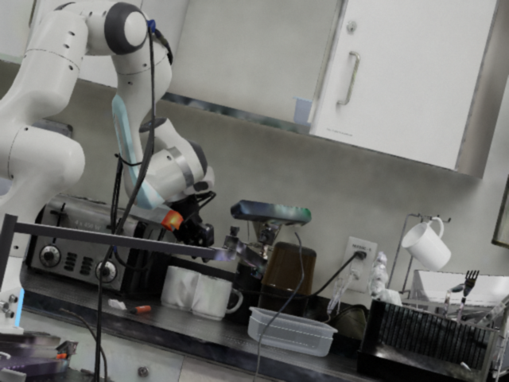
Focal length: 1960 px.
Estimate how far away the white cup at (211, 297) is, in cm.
454.6
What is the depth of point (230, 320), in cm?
447.9
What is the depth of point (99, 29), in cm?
384.3
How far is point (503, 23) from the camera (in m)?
4.233
